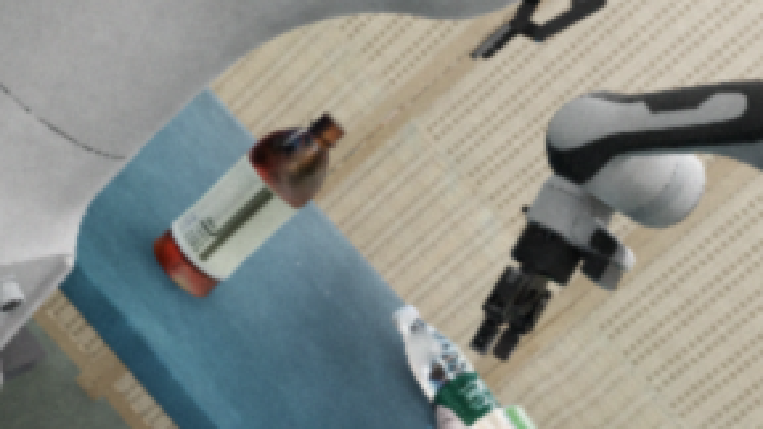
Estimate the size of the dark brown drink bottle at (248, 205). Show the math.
Actual size ≈ 19.0 cm
Edges: (172, 279), (336, 121)
Size in pixels = √((336 - 172)² + (279 - 121)²) = 228 px
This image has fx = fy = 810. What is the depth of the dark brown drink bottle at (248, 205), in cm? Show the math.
Depth = focal length · actual size / size in pixels = 810 · 19.0 / 228 = 67.5 cm
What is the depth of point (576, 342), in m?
1.523
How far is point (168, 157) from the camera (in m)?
0.895
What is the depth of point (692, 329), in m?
1.470
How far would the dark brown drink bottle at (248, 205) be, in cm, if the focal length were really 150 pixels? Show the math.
Depth = focal length · actual size / size in pixels = 150 · 19.0 / 228 = 12.5 cm
